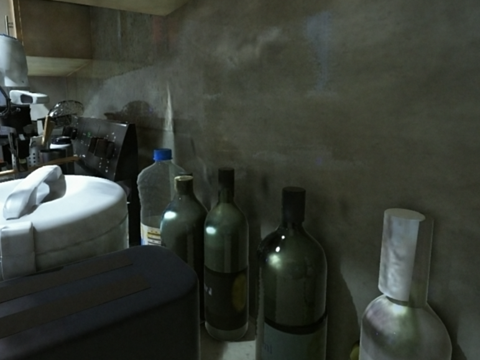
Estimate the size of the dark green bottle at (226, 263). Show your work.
Actual size ≈ 27.7 cm
Endpoints: (226, 167), (226, 341)
Apparent size = 341 - 167 = 174 px
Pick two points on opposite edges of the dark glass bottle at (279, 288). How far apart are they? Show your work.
Actual size ≈ 8.3 cm
Endpoints: (255, 288), (325, 288)
Apparent size = 325 - 255 = 70 px
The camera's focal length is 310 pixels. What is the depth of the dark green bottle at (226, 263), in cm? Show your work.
Distance from the camera = focal length * actual size / apparent size = 310 * 27.7 / 174 = 49.4 cm
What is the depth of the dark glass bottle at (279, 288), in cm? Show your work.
Distance from the camera = focal length * actual size / apparent size = 310 * 8.3 / 70 = 36.8 cm
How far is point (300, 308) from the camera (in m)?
0.356
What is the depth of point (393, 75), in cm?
30.7
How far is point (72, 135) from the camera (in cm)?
122.2
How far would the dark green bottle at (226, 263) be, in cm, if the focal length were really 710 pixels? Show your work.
Distance from the camera = focal length * actual size / apparent size = 710 * 27.7 / 174 = 113.0 cm
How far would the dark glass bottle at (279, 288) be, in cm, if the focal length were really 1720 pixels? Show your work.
Distance from the camera = focal length * actual size / apparent size = 1720 * 8.3 / 70 = 203.9 cm
